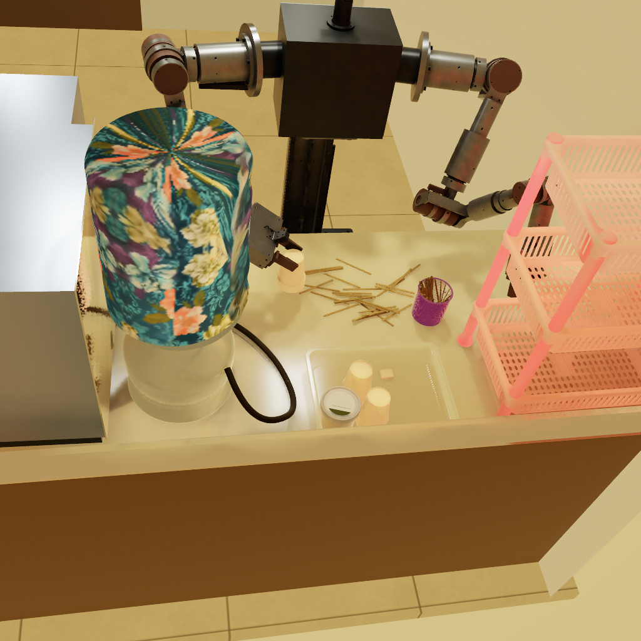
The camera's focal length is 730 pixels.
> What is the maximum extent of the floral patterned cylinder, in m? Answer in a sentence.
Taking its longest dimension, the floral patterned cylinder measures about 0.42 metres.
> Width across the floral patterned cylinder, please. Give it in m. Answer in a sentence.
Side to side, the width of the floral patterned cylinder is about 0.26 metres.
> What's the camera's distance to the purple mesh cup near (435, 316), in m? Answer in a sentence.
The purple mesh cup near (435, 316) is at a depth of 1.86 metres.
